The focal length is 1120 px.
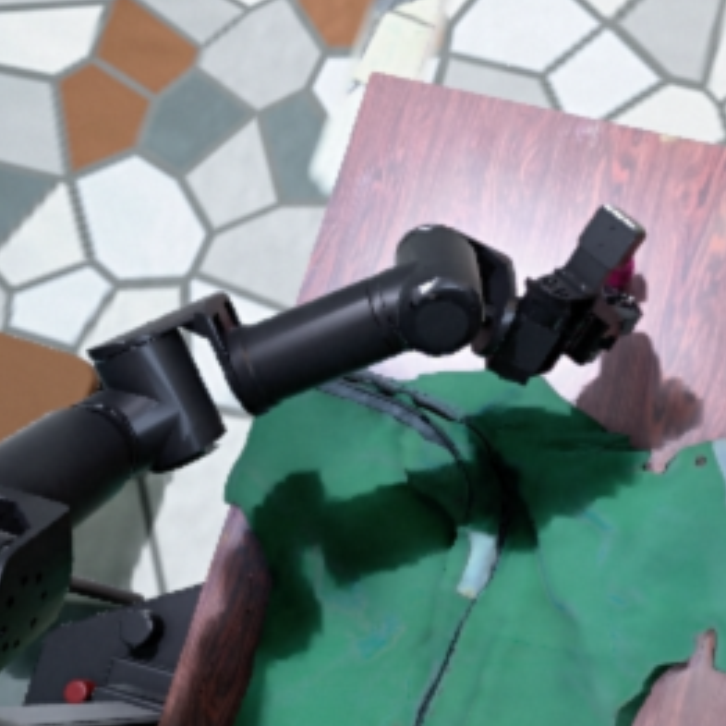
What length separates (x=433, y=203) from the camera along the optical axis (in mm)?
1389

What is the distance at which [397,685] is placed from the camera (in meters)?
1.23

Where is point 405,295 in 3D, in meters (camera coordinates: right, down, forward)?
(0.038, -0.057, 0.951)

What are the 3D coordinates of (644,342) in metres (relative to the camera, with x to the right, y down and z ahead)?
(0.329, -0.025, 1.280)

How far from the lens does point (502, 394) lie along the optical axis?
1293 mm

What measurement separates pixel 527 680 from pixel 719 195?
0.61m

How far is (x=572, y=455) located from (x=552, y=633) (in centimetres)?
19.7

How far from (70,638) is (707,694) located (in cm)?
101.6

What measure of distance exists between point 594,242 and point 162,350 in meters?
0.39

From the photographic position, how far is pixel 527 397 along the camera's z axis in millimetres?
1284

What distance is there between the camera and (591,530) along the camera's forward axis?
3.933 feet

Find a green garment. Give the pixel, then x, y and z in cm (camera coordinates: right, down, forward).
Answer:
(411, 599), at (5.6, 26.3, 125.2)

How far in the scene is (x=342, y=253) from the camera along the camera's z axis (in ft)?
4.59

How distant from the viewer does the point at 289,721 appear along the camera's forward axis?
1.25 m

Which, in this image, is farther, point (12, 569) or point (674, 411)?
point (674, 411)

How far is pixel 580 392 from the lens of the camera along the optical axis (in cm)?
128.2
